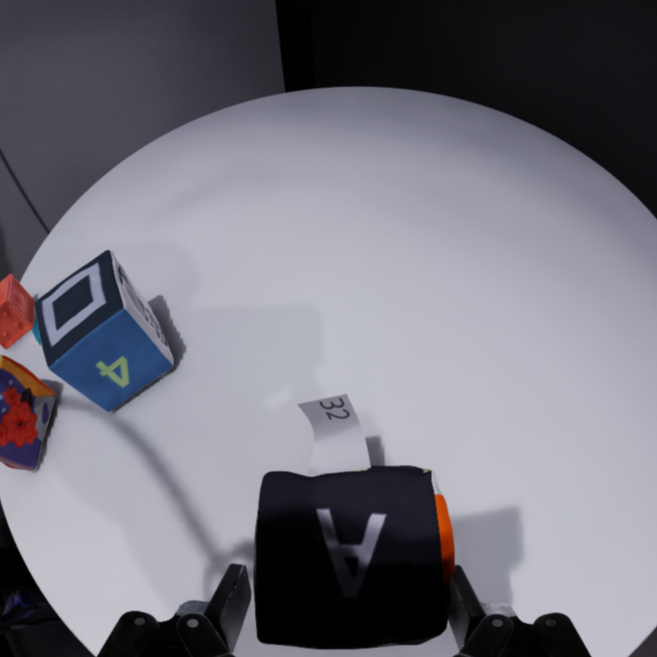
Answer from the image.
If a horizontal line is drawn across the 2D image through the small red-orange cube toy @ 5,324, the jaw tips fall below it.
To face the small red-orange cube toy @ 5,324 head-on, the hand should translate 38.5 centimeters to the left and 12.3 centimeters up.
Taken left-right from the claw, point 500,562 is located 9.8 centimeters to the right.
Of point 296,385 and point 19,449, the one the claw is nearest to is point 296,385.
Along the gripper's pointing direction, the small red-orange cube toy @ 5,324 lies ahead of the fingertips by 11.3 centimeters.
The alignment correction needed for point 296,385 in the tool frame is 3.6 centimeters to the left and 7.3 centimeters up.
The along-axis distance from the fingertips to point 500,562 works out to 3.5 centimeters.
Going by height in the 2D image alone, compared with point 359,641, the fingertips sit higher.
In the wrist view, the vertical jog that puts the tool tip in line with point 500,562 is 3.6 centimeters down.
